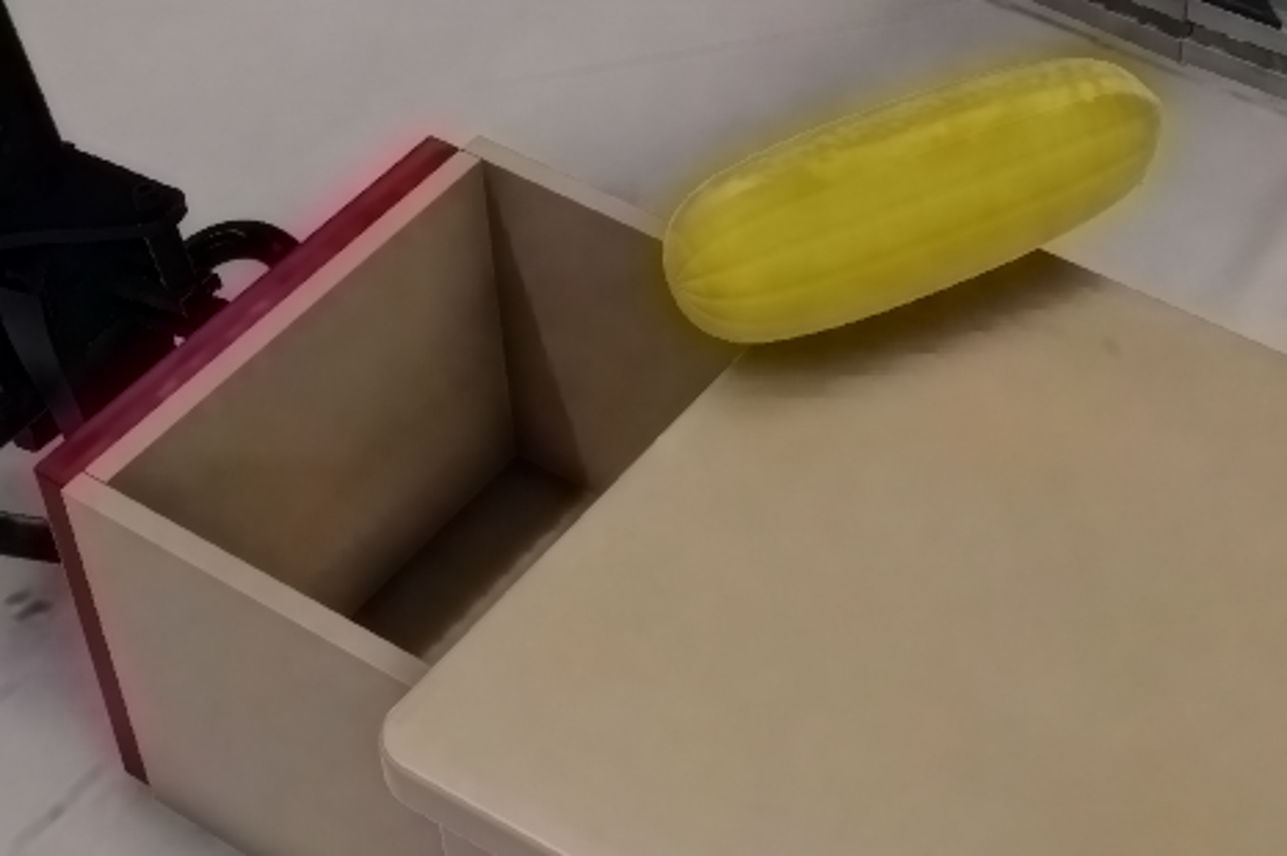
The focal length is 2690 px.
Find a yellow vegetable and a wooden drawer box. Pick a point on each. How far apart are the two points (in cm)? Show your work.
Yellow vegetable: pixel (934, 175), depth ≈ 43.7 cm
Wooden drawer box: pixel (1241, 804), depth ≈ 38.6 cm
Gap in the image plane ≈ 10.5 cm
Depth gap = 43.7 - 38.6 = 5.1 cm
Straight-line distance = √(gap in the image plane² + depth gap²) = √(10.5² + 5.1²) = 11.7 cm
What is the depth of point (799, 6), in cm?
68.9
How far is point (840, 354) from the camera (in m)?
0.451
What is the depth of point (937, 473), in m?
0.432
